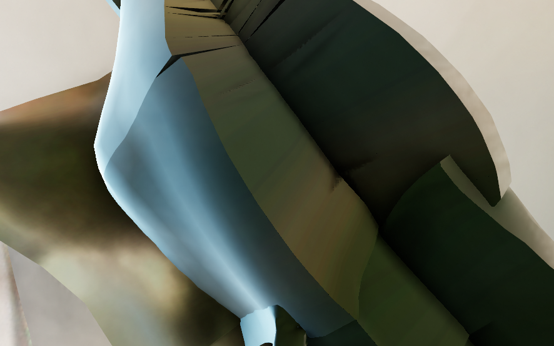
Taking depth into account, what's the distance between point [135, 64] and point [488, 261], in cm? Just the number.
12.1
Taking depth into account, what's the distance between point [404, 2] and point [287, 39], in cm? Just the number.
15.0
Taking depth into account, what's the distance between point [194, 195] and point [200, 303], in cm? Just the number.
6.2
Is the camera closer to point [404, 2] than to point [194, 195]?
no
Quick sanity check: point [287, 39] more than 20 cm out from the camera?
no
